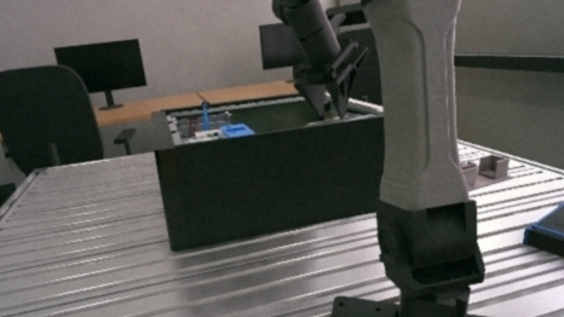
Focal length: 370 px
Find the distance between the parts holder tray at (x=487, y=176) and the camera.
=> 823 millimeters
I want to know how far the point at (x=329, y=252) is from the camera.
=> 577 millimeters
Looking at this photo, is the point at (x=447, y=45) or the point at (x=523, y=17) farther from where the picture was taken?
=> the point at (x=523, y=17)
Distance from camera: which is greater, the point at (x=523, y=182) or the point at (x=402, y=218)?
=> the point at (x=523, y=182)
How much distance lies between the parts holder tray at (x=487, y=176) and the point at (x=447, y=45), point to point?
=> 566 millimeters
